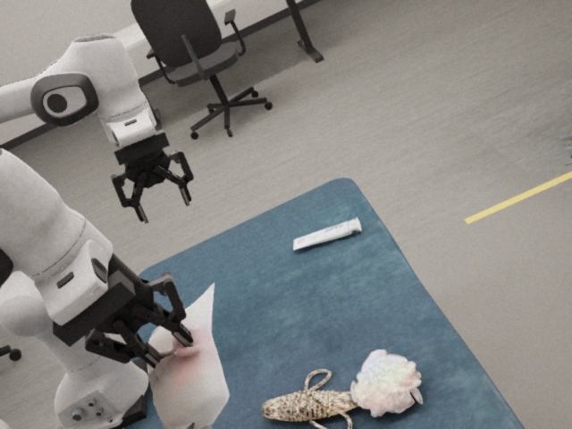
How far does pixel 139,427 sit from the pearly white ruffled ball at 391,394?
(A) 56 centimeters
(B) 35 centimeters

A

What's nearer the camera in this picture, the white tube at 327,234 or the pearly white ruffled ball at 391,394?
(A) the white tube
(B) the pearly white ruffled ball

B

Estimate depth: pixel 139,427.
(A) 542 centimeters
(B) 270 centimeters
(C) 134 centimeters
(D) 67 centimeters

C

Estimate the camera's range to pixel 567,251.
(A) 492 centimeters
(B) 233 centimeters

B

